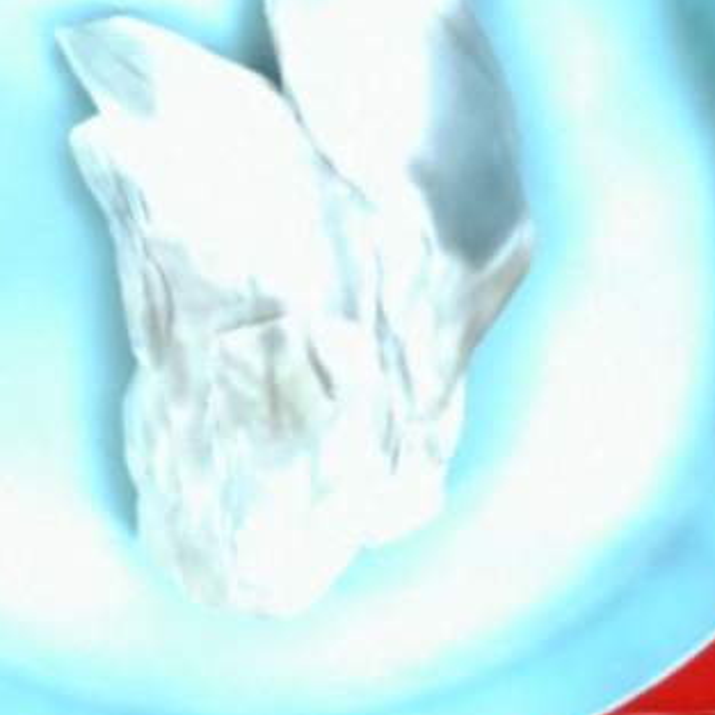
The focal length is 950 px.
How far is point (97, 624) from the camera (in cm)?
19.8
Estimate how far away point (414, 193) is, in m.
0.122
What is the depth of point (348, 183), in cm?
12.4
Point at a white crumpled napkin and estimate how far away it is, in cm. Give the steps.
Location: (394, 206)
Edges: (128, 326), (534, 255)
Span in pixels = sqrt((534 - 128)**2 + (326 - 255)**2) = 412 px
Real span ~ 5.7 cm
Depth = focal length * real span / span in pixels = 950 * 5.7 / 412 = 13.1 cm
